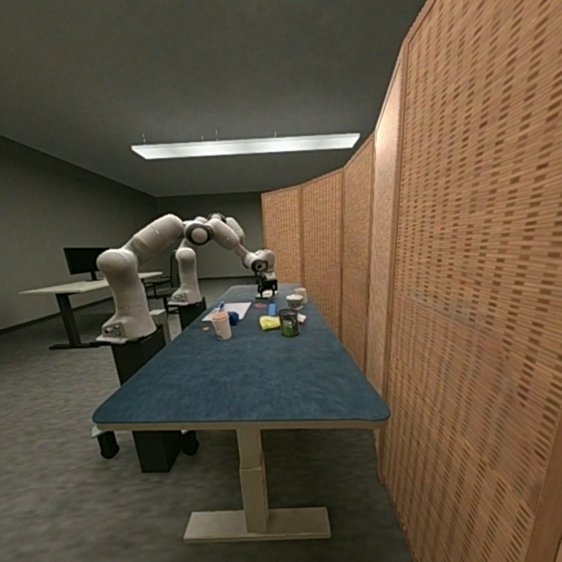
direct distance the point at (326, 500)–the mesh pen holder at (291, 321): 80 centimeters
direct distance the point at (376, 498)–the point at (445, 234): 112 centimeters
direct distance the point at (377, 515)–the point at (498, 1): 153 centimeters
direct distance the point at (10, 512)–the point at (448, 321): 190 centimeters
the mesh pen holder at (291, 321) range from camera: 75 centimeters
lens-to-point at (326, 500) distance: 79 centimeters
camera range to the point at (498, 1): 33 centimeters
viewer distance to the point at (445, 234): 46 centimeters
